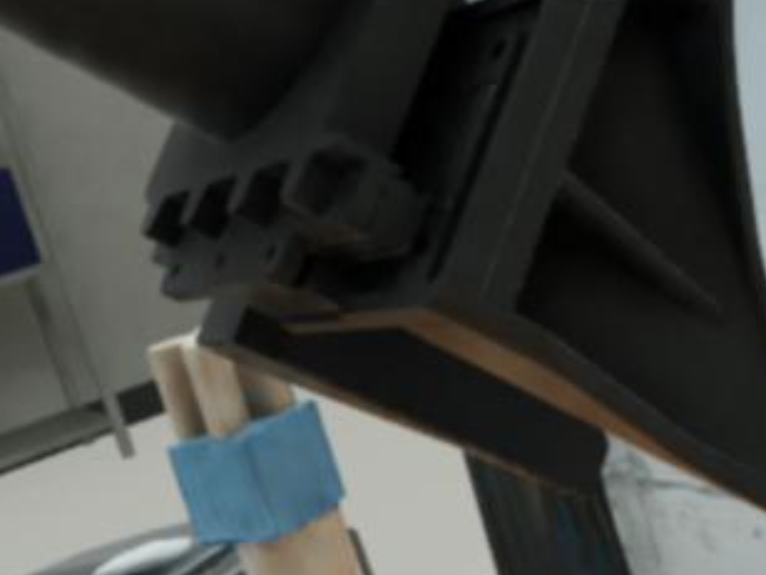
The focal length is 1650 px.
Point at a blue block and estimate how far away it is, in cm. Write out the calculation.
Position in the image: (264, 491)
Endpoints: (184, 504), (332, 455)
Size in the image = sqrt((332 - 184)^2 + (504 - 455)^2) = 156 px
Physical size ≈ 4.1 cm
Depth = focal length * physical size / size in the image = 1650 * 4.1 / 156 = 43.4 cm
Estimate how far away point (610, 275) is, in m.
0.24
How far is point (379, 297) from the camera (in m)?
0.23
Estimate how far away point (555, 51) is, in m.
0.22
